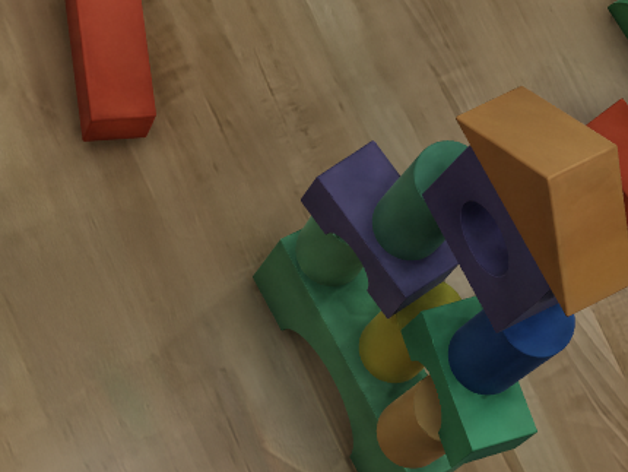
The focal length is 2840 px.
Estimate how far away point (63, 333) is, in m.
1.548
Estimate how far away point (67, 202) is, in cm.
156.9
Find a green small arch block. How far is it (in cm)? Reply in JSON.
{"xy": [488, 425], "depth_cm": 139.3}
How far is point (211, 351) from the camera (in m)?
1.566
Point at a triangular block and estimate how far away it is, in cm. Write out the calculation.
Position in the image: (564, 184)
Edges: (512, 90), (623, 288)
Size in the image = √((623 − 512)² + (288 − 90)²) = 227 px
Actual size ≈ 10.2 cm
Distance = focal length × actual size / size in the image = 2840 × 10.2 / 227 = 127.6 cm
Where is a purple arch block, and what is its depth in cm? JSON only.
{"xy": [336, 189], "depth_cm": 140.7}
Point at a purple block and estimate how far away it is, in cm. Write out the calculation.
Position in the image: (456, 200)
Edges: (445, 171), (527, 318)
Size in the image = √((527 − 445)² + (318 − 171)²) = 168 px
Actual size ≈ 7.7 cm
Distance = focal length × actual size / size in the image = 2840 × 7.7 / 168 = 130.2 cm
